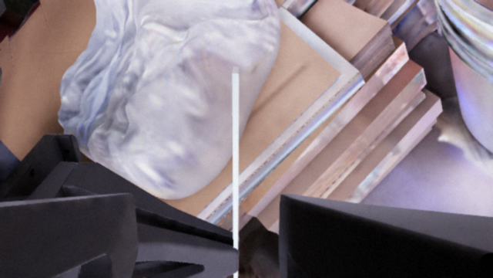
After going 130 mm forward, am I still short of the brown cardboard sheet located at (327, 96)? True or false?
Answer:
true
By how much, and which way, is the white strip off to the side of the gripper? (in millimetres)
Answer:
5 to the right
From the wrist cam's point of view, where is pixel (121, 15) relative to the gripper's aim, horizontally and vertically? (in millimetres)
Answer:
144 to the left and 74 up
Lateral offset, tool tip to the brown cardboard sheet located at (327, 96)? (in millimetres)
Answer:
89 to the right
Check the distance from my fingertips to pixel (169, 196). (in millimetres) Leave out the unit.
Answer:
325
Using the camera on my hand, how far up or down is the white strip from where I point? (in millimetres)
Answer:
16 up
How far apart are the fingertips and pixel (315, 131)? (in millimetres) Leave out the unit.
Answer:
402
